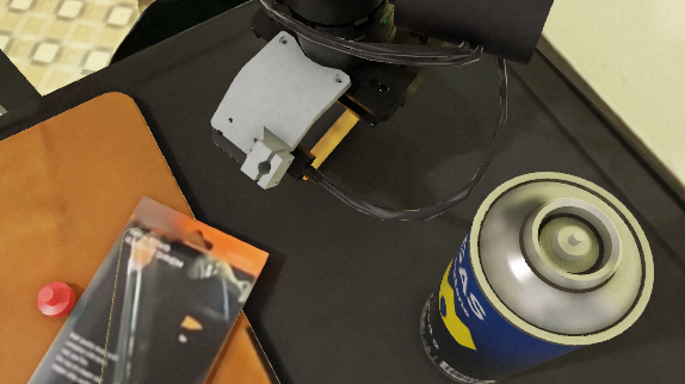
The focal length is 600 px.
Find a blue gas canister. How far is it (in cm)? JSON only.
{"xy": [594, 272], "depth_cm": 20.9}
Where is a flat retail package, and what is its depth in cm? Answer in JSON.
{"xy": [128, 377], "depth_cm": 37.0}
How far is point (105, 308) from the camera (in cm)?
39.7
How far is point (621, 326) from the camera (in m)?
0.216
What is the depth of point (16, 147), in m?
0.461
